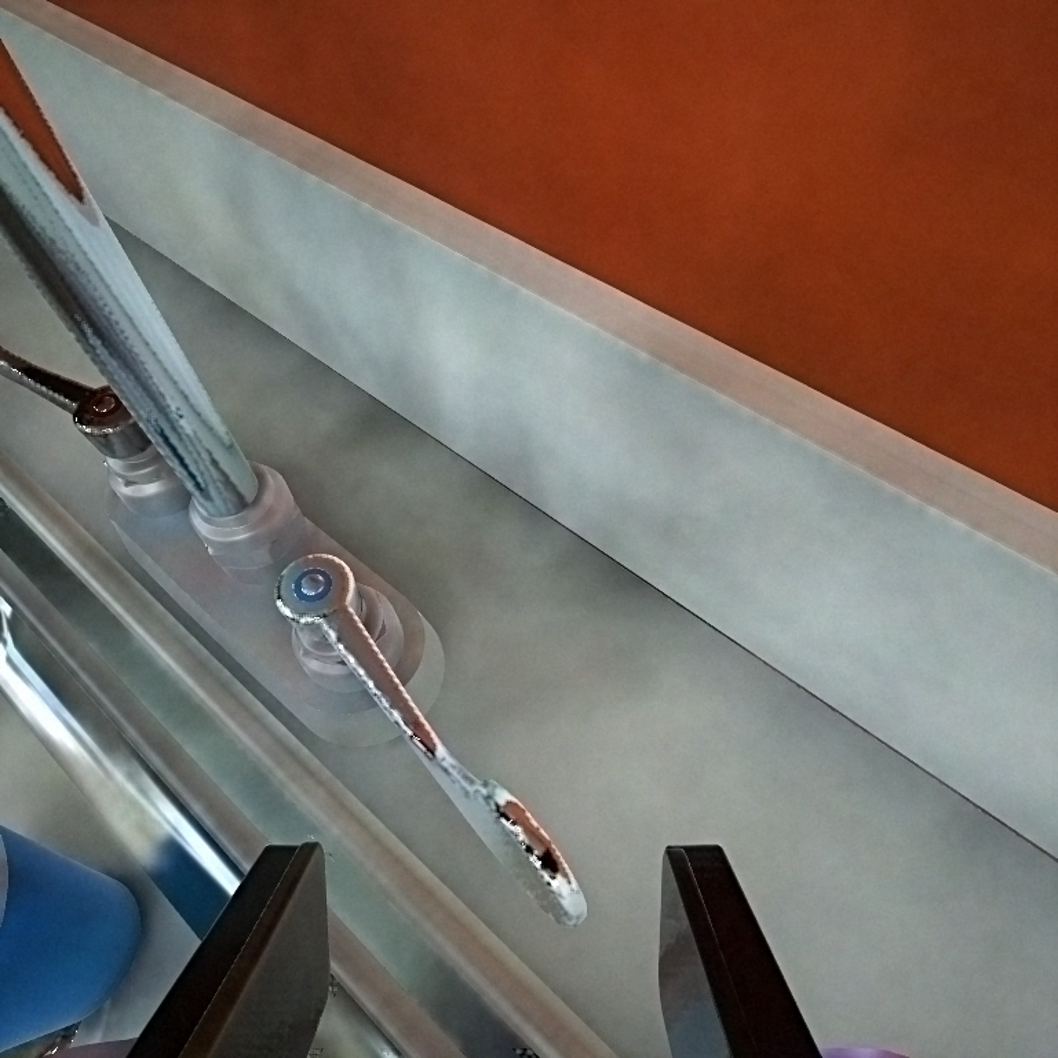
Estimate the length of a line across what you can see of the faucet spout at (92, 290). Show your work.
Real size ≈ 1.8 cm
Edge pixels: (55, 313), (133, 267)
Apparent size = √((133 − 55)² + (313 − 267)²) = 91 px
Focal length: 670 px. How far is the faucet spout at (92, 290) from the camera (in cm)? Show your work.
Depth = focal length × real size ÷ apparent size = 670 × 1.8 ÷ 91 = 13.3 cm
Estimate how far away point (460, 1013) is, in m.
0.179
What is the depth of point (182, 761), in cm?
21.4
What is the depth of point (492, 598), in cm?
25.0
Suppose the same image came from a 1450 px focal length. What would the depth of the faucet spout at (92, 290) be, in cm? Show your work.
Depth = focal length × real size ÷ apparent size = 1450 × 1.8 ÷ 91 = 28.7 cm
